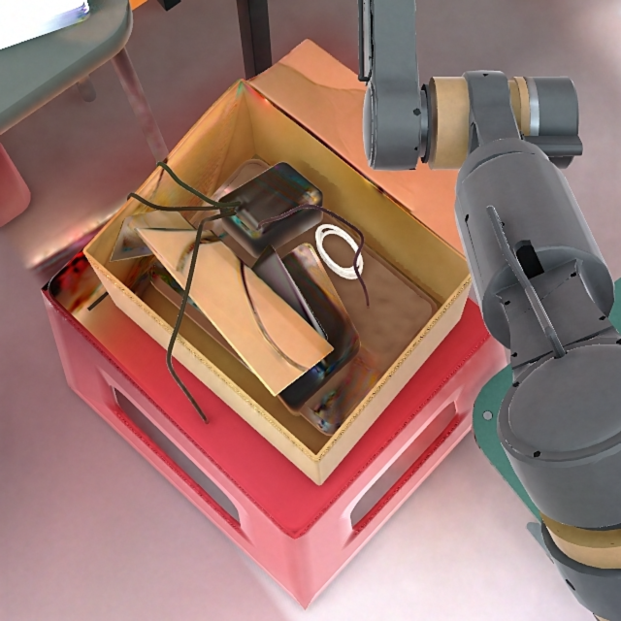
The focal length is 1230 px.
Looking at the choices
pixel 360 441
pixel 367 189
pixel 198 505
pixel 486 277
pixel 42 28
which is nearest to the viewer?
pixel 486 277

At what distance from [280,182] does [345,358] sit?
7.81 inches

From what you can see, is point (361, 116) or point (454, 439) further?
point (454, 439)

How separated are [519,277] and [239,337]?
58.6 centimetres

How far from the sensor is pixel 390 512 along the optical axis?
1699 mm

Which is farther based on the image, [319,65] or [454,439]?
[454,439]

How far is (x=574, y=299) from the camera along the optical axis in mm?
629

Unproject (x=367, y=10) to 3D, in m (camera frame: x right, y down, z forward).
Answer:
(0.040, -0.213, 0.871)

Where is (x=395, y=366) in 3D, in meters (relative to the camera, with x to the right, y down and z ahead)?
(0.082, 0.054, 1.186)

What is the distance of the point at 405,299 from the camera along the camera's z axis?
134.5cm

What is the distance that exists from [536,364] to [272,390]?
0.598m

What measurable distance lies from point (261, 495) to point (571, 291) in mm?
745

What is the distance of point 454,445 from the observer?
1744 millimetres

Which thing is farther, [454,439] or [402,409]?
[454,439]

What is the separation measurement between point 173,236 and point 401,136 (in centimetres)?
45.7

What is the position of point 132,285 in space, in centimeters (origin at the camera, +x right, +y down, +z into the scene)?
(-20.1, -2.8, 138.7)

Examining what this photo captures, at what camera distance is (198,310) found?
1379 mm

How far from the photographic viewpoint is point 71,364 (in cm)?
161.9

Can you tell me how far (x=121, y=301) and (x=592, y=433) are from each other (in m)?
0.833

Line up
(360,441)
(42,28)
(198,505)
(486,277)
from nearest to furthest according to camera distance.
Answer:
(486,277)
(42,28)
(360,441)
(198,505)

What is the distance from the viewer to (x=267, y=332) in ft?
4.043

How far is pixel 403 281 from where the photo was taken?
4.428 ft

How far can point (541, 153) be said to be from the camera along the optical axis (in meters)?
0.775
